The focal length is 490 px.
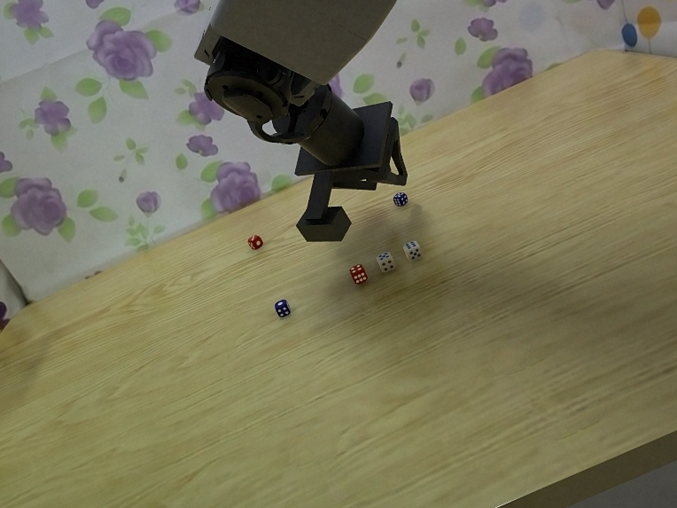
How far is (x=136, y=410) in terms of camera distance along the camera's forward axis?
0.44m

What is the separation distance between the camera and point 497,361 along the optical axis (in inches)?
13.12

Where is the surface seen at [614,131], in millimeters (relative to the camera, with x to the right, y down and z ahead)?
(300, -133, 534)

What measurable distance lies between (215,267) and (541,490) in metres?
0.47

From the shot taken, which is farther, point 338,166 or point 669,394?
point 338,166

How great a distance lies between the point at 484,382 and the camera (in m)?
0.32

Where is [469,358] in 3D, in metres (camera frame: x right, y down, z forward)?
(0.092, 0.073, 0.345)

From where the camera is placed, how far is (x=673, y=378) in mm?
276

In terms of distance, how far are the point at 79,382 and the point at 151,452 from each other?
0.606ft

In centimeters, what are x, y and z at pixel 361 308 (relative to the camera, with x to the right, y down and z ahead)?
(2.0, 4.9, 44.1)

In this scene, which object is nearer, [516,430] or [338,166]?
[516,430]

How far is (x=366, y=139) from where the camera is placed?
0.46m

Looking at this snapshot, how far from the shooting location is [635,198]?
0.42 meters

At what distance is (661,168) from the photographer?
445 mm

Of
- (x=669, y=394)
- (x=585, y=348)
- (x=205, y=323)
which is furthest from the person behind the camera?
(x=205, y=323)

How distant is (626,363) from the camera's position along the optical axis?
0.29 metres

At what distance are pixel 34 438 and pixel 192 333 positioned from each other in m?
0.17

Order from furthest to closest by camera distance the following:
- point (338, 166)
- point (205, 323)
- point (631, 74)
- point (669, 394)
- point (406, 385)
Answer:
point (631, 74)
point (205, 323)
point (338, 166)
point (406, 385)
point (669, 394)

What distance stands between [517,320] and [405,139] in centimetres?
46.3

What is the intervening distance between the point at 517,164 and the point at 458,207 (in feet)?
0.31

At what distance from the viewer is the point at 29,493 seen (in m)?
0.40

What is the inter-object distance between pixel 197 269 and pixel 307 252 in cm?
17.1
